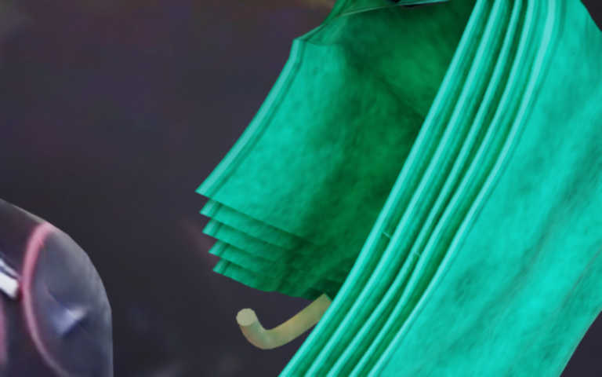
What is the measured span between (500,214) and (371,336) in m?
0.039

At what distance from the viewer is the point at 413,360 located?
1.154 ft

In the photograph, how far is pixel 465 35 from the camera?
1.060 feet

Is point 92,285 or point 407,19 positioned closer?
point 407,19

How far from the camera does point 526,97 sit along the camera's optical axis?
33.5 cm

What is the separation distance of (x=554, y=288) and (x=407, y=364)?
4.7cm

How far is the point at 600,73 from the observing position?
13.60 inches

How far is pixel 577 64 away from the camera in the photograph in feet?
1.110

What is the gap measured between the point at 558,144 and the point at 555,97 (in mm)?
14

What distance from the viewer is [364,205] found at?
0.391 metres

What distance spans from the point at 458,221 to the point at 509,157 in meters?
0.018

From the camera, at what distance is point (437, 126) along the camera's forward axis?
0.332m

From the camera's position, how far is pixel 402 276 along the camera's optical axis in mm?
341

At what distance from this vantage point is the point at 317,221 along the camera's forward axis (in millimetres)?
384

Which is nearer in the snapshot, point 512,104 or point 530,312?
point 512,104

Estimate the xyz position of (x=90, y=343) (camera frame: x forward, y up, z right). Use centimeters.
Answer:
(93.8, -9.2, -12.5)

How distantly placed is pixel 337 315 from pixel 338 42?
0.205 ft

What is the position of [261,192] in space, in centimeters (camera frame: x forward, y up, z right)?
(36.2, -0.1, -0.9)

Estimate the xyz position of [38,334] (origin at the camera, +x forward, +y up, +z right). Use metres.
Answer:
(0.915, -0.084, -0.152)

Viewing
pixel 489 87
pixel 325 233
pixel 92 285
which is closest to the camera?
pixel 489 87

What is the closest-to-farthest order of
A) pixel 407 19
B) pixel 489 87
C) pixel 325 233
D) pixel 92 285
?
pixel 489 87, pixel 407 19, pixel 325 233, pixel 92 285

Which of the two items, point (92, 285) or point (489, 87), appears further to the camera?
point (92, 285)

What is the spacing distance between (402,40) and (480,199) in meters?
0.044
